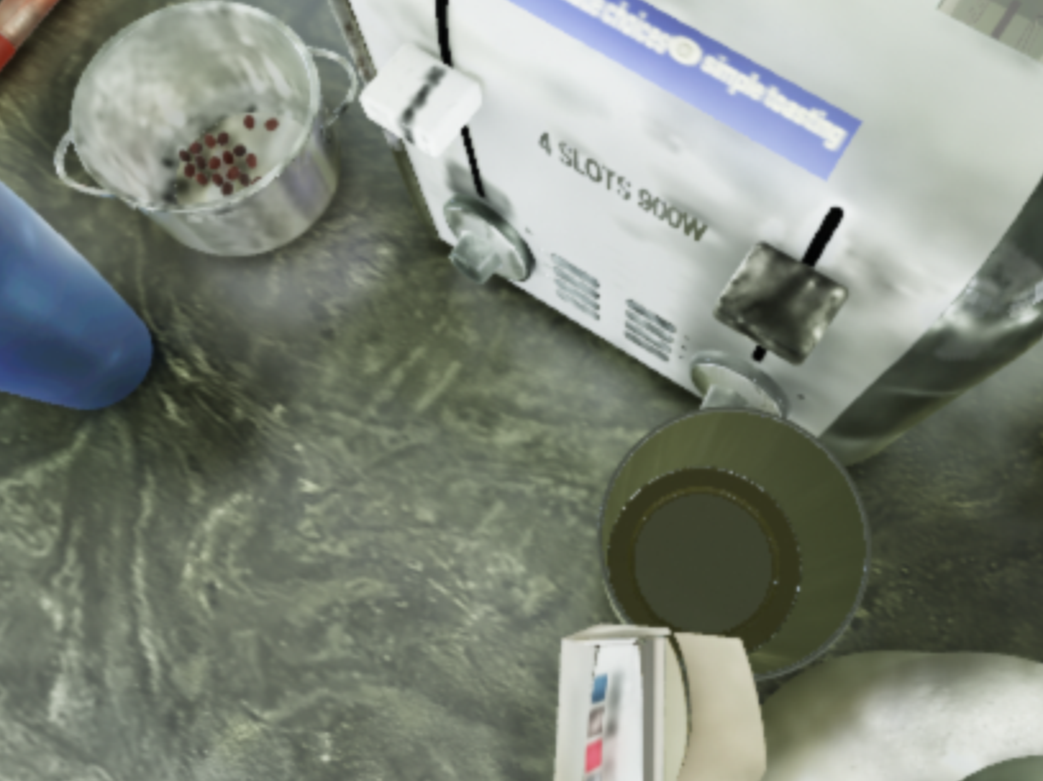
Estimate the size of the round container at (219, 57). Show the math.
Real size ~ 12.2 cm
Opposite edges: (161, 227), (269, 15)
Size in pixels = sqrt((269 - 161)**2 + (227 - 15)**2) = 238 px
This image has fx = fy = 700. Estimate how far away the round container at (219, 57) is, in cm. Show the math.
Depth = focal length * real size / size in pixels = 700 * 12.2 / 238 = 35.9 cm
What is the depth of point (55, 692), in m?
0.336
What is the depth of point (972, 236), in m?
0.190
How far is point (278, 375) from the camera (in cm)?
37.3
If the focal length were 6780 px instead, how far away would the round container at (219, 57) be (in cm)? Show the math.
Depth = focal length * real size / size in pixels = 6780 * 12.2 / 238 = 347.5 cm
